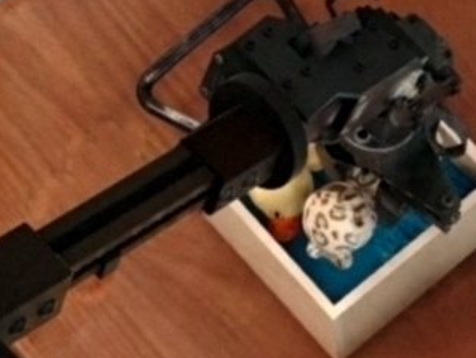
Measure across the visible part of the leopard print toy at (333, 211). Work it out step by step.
Real size ≈ 3.6 cm
Endpoints: (306, 201), (375, 227)
Size in pixels = √((375 − 306)² + (227 − 201)²) = 74 px
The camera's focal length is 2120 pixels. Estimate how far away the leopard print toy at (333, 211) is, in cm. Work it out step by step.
Depth = focal length × real size / size in pixels = 2120 × 3.6 / 74 = 103.1 cm
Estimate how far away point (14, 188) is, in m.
1.159
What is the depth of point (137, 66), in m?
1.180
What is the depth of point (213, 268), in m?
1.143
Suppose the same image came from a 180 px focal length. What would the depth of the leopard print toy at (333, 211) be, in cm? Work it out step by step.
Depth = focal length × real size / size in pixels = 180 × 3.6 / 74 = 8.8 cm
